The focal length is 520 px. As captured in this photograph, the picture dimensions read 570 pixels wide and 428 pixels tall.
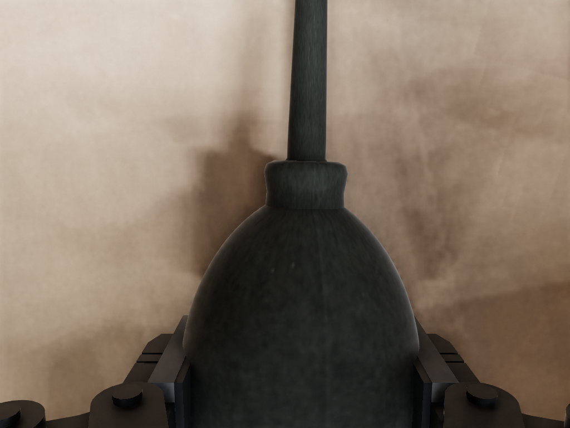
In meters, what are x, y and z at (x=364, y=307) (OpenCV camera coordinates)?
(0.015, 0.018, 0.097)

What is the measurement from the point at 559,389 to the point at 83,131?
154 mm

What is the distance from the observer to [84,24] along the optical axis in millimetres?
134

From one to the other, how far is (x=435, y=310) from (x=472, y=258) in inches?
0.71

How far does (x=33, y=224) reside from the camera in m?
0.14

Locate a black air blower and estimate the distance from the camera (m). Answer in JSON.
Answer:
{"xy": [265, 324], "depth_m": 0.094}

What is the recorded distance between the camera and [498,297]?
14.7 cm

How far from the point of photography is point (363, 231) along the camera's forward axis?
108mm

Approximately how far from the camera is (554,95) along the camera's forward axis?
0.14 metres

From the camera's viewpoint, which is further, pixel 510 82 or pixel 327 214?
pixel 510 82

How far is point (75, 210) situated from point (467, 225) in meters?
0.11

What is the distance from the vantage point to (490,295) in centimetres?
14.6

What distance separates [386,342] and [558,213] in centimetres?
7.6

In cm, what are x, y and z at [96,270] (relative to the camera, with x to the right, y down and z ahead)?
(-5.3, 1.6, 14.6)

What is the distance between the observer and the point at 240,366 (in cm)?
9.4

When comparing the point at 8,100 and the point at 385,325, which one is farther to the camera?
the point at 8,100

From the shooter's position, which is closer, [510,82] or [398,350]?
[398,350]

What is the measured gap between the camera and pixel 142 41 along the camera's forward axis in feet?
0.44
